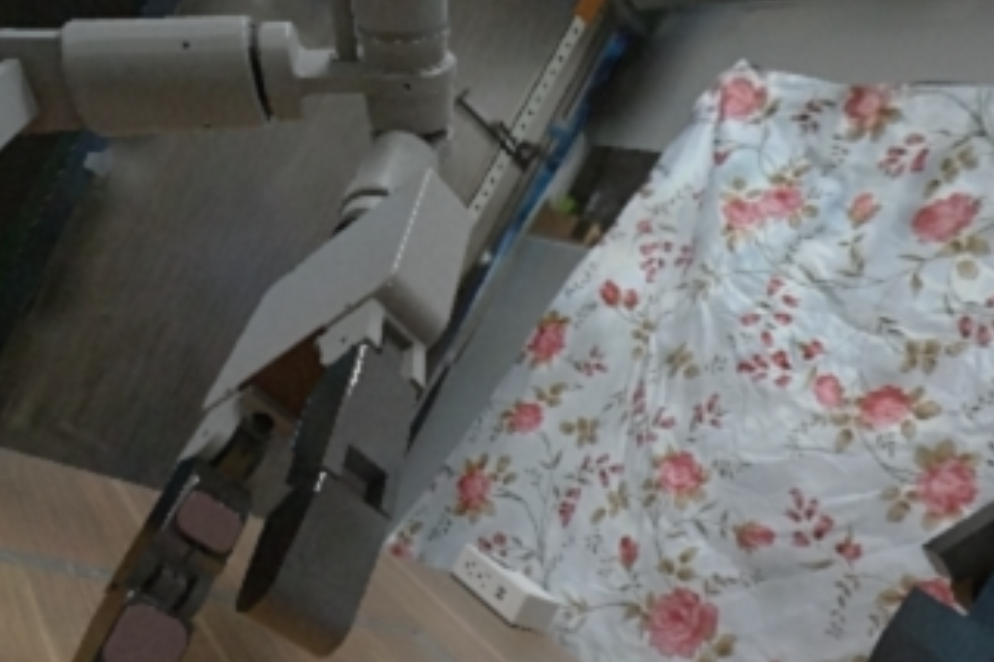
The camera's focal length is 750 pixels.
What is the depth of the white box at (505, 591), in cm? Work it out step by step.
Actual size ≈ 15.1 cm
Edge pixels: (459, 556), (549, 625)
Size in pixels = sqrt((549 - 459)^2 + (625 - 556)^2) = 113 px
Distance = focal length * actual size / size in pixels = 750 * 15.1 / 113 = 100.2 cm
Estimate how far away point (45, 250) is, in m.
1.61
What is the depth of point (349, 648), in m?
0.62
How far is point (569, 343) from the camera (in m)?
1.12
